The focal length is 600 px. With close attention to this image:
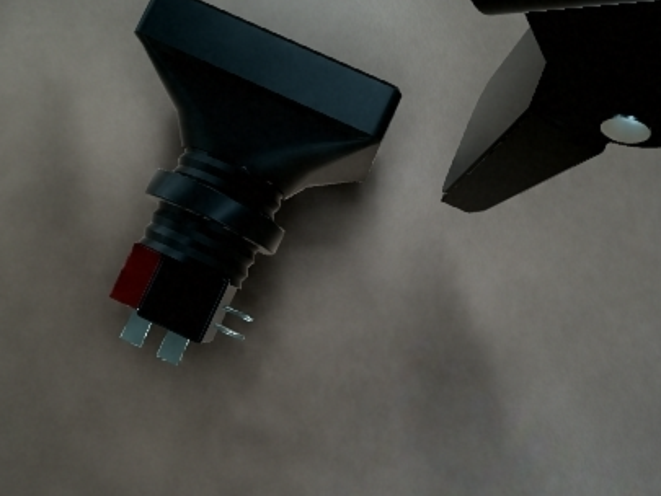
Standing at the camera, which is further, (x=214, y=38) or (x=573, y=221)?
(x=573, y=221)

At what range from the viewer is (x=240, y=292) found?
13.6 centimetres

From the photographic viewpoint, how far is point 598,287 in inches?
5.62

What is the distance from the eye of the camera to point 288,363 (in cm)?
13.4

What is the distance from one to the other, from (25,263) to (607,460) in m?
0.139

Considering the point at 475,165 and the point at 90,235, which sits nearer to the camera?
the point at 475,165

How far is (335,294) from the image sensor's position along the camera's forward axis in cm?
13.8

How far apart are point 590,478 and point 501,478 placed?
20mm

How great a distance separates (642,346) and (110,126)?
13.5cm

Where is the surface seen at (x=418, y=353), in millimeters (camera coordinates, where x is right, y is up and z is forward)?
(20, -24, 136)

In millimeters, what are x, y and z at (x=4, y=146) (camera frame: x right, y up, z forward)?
(-77, 24, 139)

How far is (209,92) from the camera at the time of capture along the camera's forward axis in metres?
0.111

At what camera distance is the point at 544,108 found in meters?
0.066

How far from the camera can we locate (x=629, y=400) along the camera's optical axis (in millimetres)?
138

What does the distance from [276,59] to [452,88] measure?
57 mm

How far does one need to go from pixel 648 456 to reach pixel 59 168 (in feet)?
0.492

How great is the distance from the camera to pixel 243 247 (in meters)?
0.117

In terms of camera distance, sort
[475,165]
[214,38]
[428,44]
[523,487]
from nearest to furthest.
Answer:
1. [475,165]
2. [214,38]
3. [523,487]
4. [428,44]

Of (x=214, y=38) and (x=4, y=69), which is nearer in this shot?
(x=214, y=38)

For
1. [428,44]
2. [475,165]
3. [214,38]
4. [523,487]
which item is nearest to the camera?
[475,165]

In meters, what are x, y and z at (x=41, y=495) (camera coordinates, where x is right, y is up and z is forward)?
(-0.062, -0.053, 0.124)

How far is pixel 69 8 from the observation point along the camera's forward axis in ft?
0.482

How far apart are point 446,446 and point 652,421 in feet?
0.155
